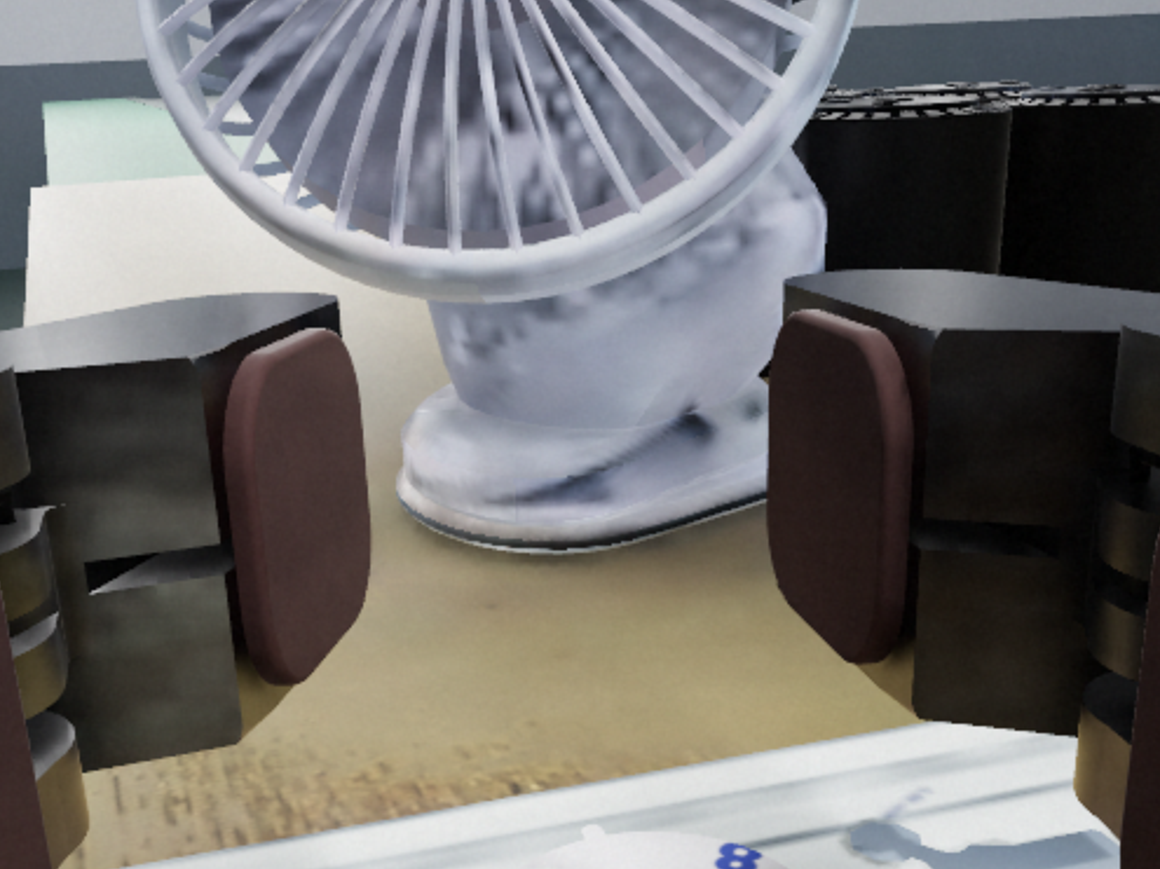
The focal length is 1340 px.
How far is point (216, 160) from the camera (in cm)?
26.2
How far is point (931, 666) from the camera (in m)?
0.11
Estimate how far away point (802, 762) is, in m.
0.20
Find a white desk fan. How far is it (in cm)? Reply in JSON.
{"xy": [397, 64], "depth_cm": 26.4}
